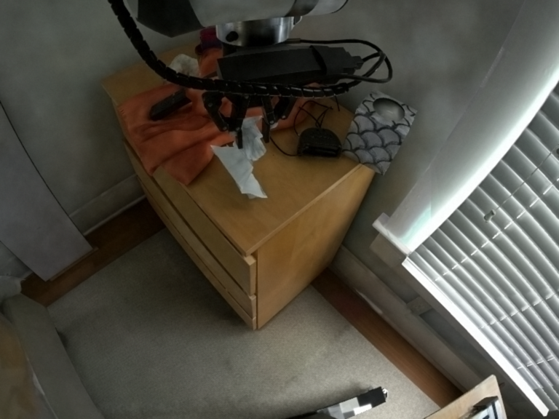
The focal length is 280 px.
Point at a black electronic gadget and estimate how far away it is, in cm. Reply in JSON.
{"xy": [320, 145], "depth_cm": 58.2}
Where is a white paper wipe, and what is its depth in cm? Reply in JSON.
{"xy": [241, 171], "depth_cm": 47.9}
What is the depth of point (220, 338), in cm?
105.5
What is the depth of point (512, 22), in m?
0.311
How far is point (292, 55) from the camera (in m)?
0.254
